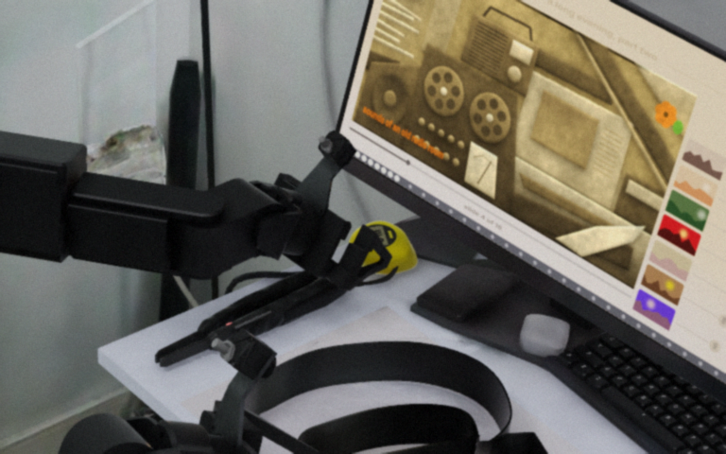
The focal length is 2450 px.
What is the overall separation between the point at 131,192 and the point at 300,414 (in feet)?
0.896

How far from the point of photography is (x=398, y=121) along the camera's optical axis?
2.517 metres

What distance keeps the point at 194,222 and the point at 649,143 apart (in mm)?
444

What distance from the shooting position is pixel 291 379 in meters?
2.413

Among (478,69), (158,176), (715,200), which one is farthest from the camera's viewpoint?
(158,176)

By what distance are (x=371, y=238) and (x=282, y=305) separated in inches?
4.79

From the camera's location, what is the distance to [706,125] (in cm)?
227.2

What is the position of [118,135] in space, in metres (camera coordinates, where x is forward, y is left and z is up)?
(3.175, 0.317, 0.118)

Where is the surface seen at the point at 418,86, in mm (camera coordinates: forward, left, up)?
(2491, -56, 143)

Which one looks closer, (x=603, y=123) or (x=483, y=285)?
(x=603, y=123)

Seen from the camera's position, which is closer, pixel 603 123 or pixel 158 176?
pixel 603 123

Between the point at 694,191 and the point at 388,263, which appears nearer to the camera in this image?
the point at 694,191

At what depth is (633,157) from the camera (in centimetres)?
233.3

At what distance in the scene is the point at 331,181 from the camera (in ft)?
8.124

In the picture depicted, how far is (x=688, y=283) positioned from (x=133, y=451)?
82.3cm

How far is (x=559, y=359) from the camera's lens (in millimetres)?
2486

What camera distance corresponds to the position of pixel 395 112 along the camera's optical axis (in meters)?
2.517

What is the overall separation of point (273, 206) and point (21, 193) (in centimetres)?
24.6

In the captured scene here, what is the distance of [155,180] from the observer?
323.7cm

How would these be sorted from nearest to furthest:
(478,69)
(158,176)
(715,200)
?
(715,200) → (478,69) → (158,176)

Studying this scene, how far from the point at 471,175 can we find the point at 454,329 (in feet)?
0.568

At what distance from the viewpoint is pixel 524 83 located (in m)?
2.402

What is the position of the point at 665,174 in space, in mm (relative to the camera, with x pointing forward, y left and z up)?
(2314, -285, 50)
